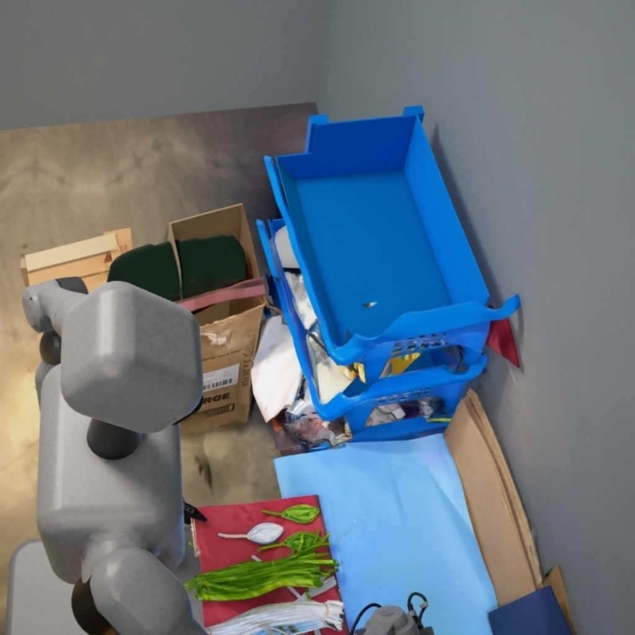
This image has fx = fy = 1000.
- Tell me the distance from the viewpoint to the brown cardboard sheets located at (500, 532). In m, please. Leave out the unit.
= 2.07
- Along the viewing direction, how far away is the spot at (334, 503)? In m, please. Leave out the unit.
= 2.16
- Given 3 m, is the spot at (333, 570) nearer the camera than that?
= Yes
